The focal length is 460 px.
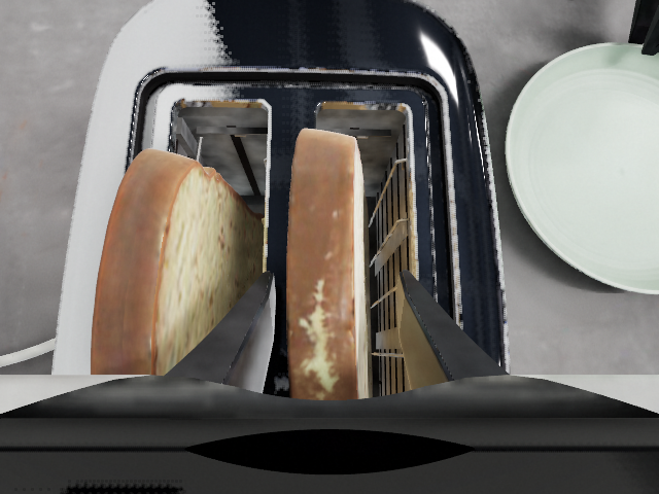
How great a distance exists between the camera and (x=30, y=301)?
1.077 ft

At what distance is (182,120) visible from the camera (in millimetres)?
180

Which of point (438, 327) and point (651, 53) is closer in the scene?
point (438, 327)

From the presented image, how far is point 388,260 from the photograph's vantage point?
0.739 ft

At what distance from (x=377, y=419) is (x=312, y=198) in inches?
4.28

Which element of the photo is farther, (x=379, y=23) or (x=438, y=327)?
(x=379, y=23)

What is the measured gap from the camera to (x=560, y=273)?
0.342 meters

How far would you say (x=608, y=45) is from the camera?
1.163 feet

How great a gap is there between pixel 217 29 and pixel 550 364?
30.3 cm

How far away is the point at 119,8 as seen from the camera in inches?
15.08

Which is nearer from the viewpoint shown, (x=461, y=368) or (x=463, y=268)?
(x=461, y=368)

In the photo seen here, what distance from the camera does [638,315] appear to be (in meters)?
0.337

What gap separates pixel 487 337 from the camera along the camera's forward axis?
0.152 m

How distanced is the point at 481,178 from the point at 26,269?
0.326 metres

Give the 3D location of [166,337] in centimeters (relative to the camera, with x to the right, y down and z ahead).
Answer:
(-4.3, 2.4, 12.1)

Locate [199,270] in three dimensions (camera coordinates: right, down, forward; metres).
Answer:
(-0.042, 0.007, 0.146)

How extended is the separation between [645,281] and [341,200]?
0.307 metres
